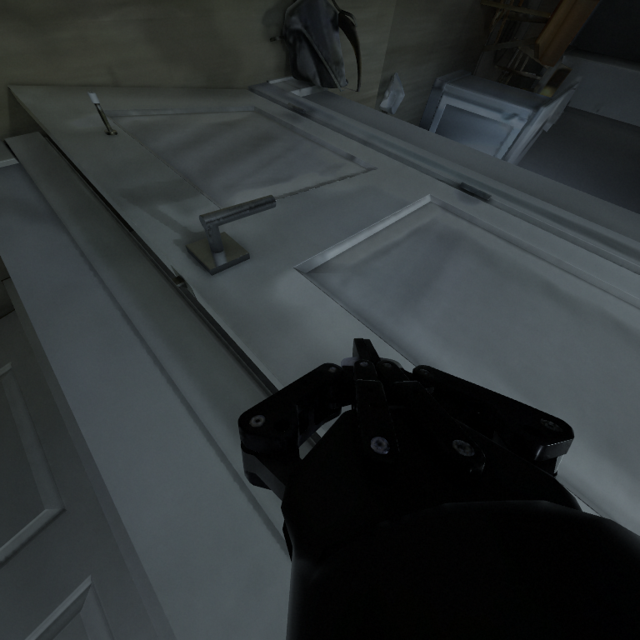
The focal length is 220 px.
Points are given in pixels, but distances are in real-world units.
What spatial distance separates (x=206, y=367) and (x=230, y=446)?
11.9cm

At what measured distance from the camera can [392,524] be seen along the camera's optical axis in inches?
1.48

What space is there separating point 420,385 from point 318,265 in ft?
0.982

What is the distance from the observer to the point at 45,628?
0.520 metres

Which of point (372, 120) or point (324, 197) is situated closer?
point (324, 197)

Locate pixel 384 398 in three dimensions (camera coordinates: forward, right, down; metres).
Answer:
(0.087, 0.026, 0.031)

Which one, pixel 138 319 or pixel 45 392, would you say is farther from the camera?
pixel 45 392

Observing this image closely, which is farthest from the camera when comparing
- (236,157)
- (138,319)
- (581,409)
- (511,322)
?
(236,157)

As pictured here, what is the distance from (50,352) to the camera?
345mm

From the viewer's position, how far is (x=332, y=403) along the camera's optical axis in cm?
11.6

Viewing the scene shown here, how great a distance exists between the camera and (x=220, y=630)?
0.216 metres

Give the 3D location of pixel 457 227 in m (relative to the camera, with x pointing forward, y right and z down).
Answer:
(0.511, 0.323, -0.217)

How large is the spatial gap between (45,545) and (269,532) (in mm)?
814

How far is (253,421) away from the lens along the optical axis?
3.20 inches

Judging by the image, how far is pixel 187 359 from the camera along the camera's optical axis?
340 millimetres

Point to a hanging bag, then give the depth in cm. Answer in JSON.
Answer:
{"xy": [322, 22], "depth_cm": 88.2}

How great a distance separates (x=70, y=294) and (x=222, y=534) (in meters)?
0.480

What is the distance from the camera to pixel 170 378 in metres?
0.336
